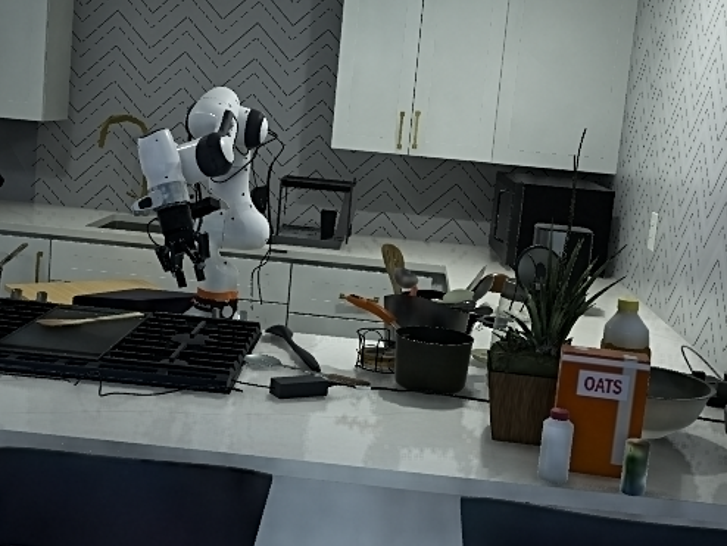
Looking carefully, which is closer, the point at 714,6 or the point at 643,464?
the point at 643,464

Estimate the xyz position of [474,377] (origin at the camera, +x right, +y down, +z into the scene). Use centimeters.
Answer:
(24.8, 23.3, 246.0)

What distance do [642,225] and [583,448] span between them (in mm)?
2008

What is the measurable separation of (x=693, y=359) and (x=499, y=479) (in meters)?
1.22

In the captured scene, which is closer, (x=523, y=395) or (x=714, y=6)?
(x=523, y=395)

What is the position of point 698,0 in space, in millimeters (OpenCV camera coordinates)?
(1000, -814, 3287)

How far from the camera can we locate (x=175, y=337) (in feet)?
8.34

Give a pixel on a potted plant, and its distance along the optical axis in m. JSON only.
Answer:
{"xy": [514, 389], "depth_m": 1.982}

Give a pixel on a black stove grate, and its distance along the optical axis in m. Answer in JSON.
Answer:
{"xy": [234, 342], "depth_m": 2.479}

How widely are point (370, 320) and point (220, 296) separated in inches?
44.97

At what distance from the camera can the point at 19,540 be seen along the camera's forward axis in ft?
5.37

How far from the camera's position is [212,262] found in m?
3.03

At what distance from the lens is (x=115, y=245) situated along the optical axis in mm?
4120

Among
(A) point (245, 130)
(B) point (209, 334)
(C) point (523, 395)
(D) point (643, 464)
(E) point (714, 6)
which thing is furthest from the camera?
(E) point (714, 6)

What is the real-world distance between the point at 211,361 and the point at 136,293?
1034mm

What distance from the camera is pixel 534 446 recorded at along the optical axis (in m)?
2.01

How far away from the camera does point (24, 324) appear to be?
2.43 m

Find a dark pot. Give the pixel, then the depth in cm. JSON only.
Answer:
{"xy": [437, 352], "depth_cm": 224.9}

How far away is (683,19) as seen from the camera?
11.294 ft

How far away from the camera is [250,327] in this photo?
259.9cm
